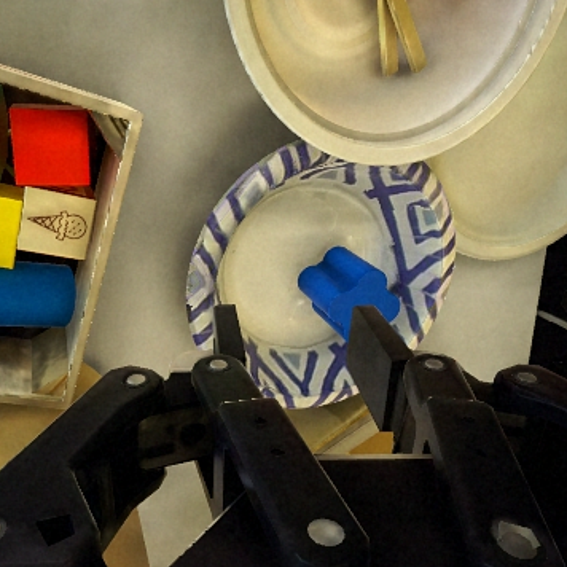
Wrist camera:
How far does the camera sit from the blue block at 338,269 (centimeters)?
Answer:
30.3 cm
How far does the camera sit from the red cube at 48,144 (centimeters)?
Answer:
21.8 cm
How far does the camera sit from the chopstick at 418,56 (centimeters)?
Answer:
26.7 cm
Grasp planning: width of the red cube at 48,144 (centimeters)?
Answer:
2.9 cm
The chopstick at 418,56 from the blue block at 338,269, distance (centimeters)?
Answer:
10.9 cm
